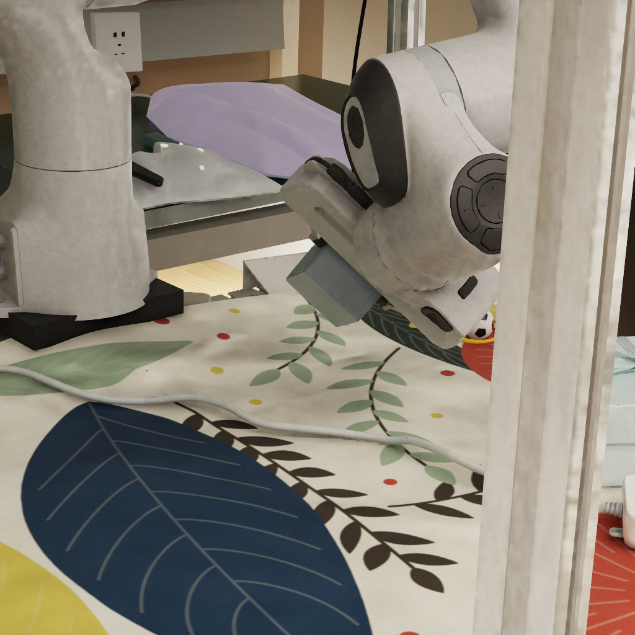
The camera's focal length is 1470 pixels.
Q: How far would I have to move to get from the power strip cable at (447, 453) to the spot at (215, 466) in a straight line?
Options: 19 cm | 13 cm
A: 19 cm
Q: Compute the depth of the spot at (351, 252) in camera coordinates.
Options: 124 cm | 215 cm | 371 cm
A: 124 cm
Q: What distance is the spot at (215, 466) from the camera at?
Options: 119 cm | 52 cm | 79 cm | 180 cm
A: 119 cm
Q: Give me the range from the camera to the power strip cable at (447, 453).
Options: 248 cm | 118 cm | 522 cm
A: 118 cm
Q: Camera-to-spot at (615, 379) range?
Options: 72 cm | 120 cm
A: 120 cm
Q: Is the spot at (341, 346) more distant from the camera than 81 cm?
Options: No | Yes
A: Yes
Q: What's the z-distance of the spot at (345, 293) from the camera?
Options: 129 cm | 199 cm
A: 129 cm
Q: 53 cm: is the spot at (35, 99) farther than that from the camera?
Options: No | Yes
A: Yes
